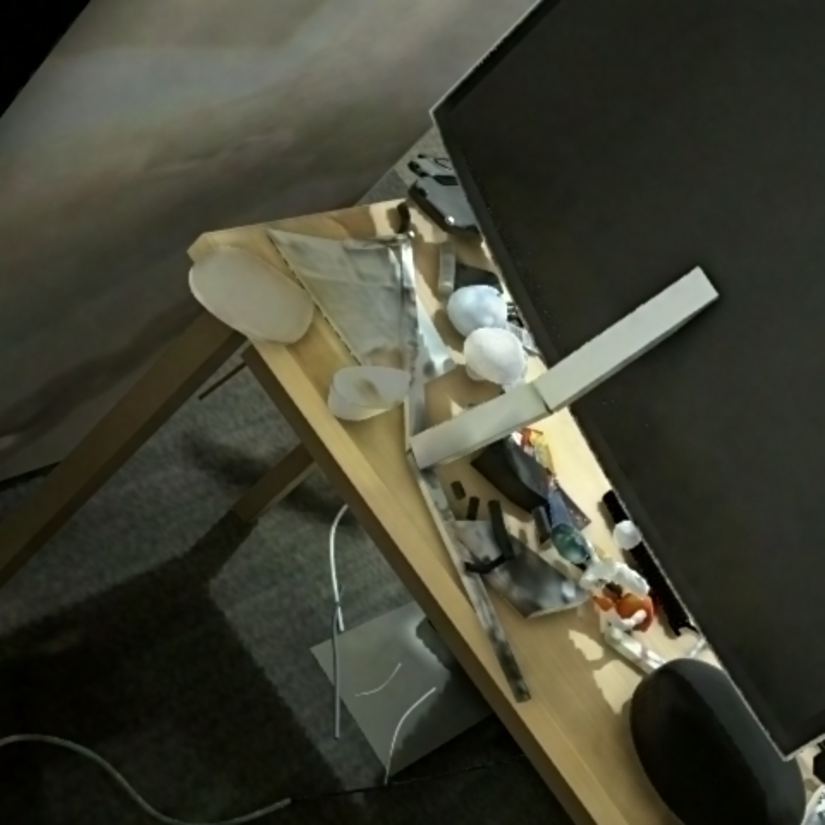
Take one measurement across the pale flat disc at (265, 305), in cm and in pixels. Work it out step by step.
Physical span ≈ 10.7 cm
Edges: (196, 259), (305, 332)
Span in the image = √((305 − 196)² + (332 − 259)²) = 131 px
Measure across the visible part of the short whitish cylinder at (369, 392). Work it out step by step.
Physical span ≈ 4.4 cm
Edges: (369, 366), (369, 417)
Span in the image = 417 − 366 = 51 px
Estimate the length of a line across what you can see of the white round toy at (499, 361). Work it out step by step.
Physical span ≈ 5.7 cm
Edges: (465, 361), (525, 361)
Span in the image = 525 − 465 = 60 px
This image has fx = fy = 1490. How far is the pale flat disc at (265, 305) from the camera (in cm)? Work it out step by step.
Distance from the camera = focal length × physical span ÷ span in the image = 1490 × 10.7 ÷ 131 = 121.7 cm
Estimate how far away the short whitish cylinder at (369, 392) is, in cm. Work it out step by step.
Distance from the camera = focal length × physical span ÷ span in the image = 1490 × 4.4 ÷ 51 = 128.5 cm
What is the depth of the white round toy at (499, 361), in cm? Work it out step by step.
Distance from the camera = focal length × physical span ÷ span in the image = 1490 × 5.7 ÷ 60 = 141.6 cm
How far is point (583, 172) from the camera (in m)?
1.30
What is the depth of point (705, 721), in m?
1.26
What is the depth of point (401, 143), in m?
1.78
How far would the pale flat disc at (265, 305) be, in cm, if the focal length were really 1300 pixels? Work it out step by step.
Distance from the camera = focal length × physical span ÷ span in the image = 1300 × 10.7 ÷ 131 = 106.2 cm
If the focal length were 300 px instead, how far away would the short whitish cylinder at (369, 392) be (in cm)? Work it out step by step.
Distance from the camera = focal length × physical span ÷ span in the image = 300 × 4.4 ÷ 51 = 25.9 cm
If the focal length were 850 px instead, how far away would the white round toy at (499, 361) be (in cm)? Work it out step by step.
Distance from the camera = focal length × physical span ÷ span in the image = 850 × 5.7 ÷ 60 = 80.8 cm
